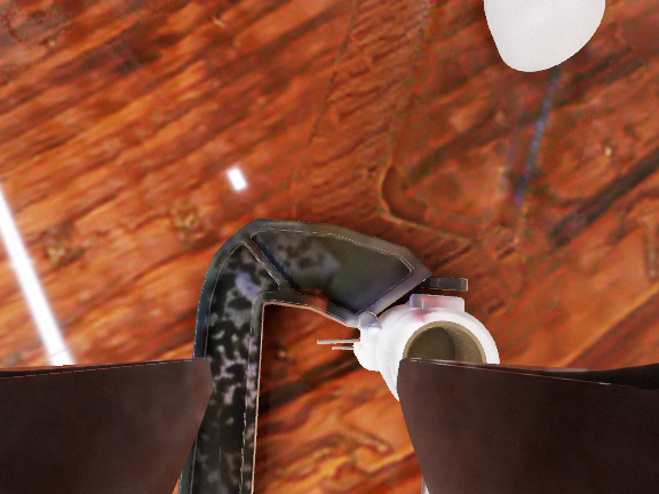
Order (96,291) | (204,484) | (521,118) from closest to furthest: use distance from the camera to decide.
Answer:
(204,484) < (96,291) < (521,118)

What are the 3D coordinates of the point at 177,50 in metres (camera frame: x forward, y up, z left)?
(0.202, 0.123, 0.096)

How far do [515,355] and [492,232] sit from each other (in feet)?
0.23

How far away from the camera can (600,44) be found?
0.695 ft

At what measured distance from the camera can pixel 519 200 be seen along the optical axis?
0.648ft

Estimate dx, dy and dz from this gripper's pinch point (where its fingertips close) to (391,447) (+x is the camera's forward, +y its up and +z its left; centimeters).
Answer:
(8.1, -7.1, -4.1)

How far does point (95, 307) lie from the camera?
181 mm

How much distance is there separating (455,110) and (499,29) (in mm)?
43

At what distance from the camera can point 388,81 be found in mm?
204

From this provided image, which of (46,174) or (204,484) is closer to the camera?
(204,484)

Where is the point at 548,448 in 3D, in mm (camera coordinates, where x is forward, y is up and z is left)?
(38, -23, -25)

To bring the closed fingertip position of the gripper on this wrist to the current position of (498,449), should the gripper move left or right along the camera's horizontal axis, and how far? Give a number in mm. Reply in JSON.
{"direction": "right", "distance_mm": 32}

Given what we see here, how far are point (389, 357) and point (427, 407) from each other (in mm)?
55

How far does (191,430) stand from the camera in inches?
3.19

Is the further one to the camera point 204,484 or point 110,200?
point 110,200

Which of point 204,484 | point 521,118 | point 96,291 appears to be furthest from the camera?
point 521,118

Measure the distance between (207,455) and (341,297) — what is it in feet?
0.33

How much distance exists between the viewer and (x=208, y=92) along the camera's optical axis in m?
0.20

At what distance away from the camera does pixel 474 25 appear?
211mm

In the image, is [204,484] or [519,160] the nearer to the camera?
[204,484]

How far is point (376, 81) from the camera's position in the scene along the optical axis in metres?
0.20

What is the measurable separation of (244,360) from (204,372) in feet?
0.25

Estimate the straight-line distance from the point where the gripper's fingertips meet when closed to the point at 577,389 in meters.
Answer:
0.07

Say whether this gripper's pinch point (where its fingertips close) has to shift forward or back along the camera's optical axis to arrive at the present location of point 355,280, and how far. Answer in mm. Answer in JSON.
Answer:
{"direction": "forward", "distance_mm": 68}

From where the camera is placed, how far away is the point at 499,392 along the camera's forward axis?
1.86 inches

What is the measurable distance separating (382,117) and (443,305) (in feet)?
0.41

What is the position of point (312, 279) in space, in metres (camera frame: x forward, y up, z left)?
(0.166, -0.017, 0.009)
